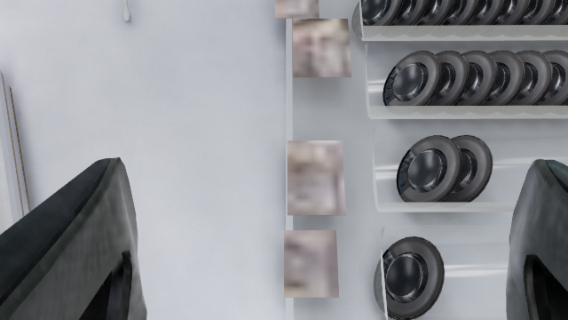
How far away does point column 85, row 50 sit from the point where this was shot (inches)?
12.8
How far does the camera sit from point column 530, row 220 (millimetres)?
79
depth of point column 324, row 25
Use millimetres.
296
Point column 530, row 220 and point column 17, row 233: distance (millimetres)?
59
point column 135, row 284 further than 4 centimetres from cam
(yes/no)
yes
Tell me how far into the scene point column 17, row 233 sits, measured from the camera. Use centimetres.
6.2
